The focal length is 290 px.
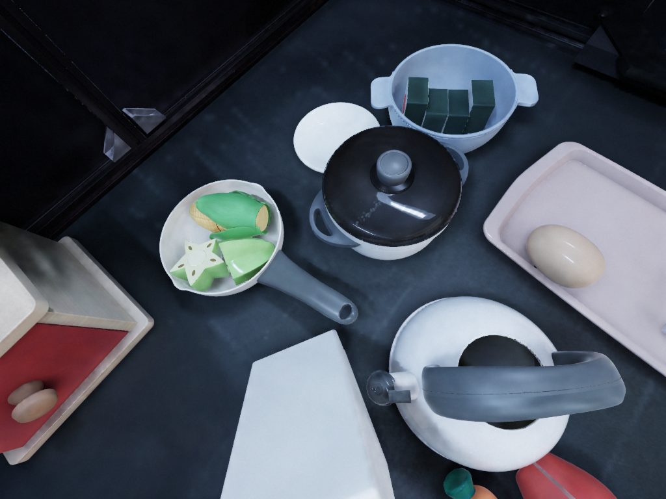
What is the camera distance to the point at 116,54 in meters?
0.29

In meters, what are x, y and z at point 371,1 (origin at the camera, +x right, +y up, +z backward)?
(0.054, 0.355, -0.414)

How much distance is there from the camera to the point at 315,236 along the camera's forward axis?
295 millimetres

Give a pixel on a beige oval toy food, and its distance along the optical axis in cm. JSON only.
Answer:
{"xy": [556, 242], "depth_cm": 23.1}

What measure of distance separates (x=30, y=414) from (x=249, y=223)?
0.20m

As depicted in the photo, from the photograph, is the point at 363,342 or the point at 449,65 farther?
the point at 449,65

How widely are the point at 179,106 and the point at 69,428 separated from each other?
34.6 centimetres

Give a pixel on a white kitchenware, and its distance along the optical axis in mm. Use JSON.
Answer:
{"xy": [504, 397], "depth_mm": 127}

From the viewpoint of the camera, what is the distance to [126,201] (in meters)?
0.33

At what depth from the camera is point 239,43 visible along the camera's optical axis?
1.266ft

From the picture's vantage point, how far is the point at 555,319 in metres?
0.25

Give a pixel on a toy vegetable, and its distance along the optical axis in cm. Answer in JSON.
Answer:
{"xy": [250, 212], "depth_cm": 26.0}

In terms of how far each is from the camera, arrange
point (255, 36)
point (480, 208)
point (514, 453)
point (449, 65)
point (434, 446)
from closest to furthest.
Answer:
point (514, 453) < point (434, 446) < point (480, 208) < point (449, 65) < point (255, 36)

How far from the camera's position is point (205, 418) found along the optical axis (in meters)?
0.24

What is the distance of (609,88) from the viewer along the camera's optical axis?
0.33 meters

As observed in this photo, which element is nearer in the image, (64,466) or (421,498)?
(421,498)

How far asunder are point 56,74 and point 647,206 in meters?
0.54

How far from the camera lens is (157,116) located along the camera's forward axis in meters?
0.33

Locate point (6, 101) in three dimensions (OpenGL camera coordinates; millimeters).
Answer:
(-280, 128, -248)

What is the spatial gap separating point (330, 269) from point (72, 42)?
31.0cm

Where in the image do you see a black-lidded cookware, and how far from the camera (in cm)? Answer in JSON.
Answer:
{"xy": [377, 196], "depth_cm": 22.6}

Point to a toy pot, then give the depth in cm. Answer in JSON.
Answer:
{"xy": [369, 248], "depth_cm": 24.7}
